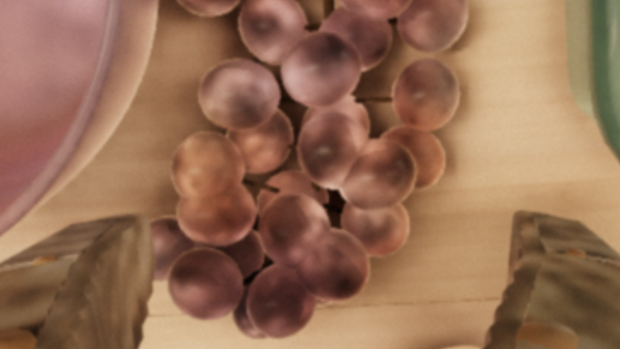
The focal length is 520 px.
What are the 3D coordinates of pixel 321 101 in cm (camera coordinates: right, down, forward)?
(0.3, -2.0, 14.1)

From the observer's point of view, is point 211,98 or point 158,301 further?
point 158,301

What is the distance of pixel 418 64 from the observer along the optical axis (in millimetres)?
149

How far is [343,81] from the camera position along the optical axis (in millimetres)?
137

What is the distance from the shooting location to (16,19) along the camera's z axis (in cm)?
18.3

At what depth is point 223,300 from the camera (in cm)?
15.5

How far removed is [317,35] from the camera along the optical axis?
0.138 meters

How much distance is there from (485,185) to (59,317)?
0.421 ft

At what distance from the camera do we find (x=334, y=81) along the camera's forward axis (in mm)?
137

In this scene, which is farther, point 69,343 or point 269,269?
point 269,269

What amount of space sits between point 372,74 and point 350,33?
2.4 cm

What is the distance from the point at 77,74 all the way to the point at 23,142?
0.028m

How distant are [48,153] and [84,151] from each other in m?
0.053

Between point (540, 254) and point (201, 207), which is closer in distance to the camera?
point (540, 254)

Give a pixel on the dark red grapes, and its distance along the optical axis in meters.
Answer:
(218, 255), 0.160 meters

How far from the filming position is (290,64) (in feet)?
0.456

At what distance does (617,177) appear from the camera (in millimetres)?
155

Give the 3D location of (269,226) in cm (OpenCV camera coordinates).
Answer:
(-1.0, 1.4, 14.7)
